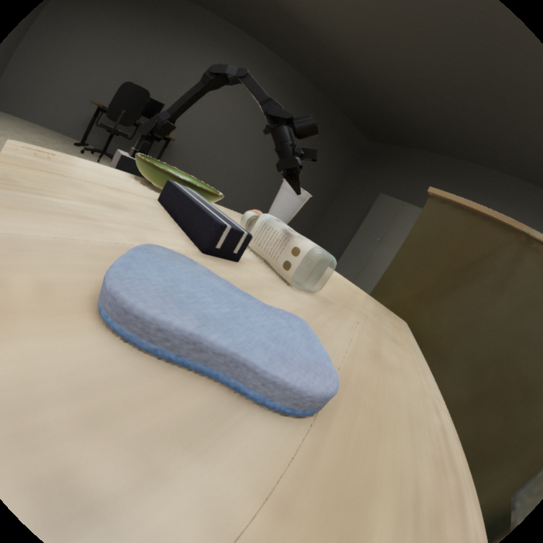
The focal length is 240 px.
Seen from the camera, the white plastic bottle at (285, 260) lies at a depth of 11.7 inches.
Seen from the camera, the point at (11, 201) lies at a depth of 3.5 inches.
Seen from the camera, the point at (226, 303) lies at a depth of 4.7 inches.
Seen from the camera, the blue sponge at (146, 283) lies at a depth of 3.6 inches.
Seen from the camera, the point at (103, 208) lies at a depth of 6.9 inches.
Seen from the camera, the point at (310, 135) lies at a depth of 23.8 inches.
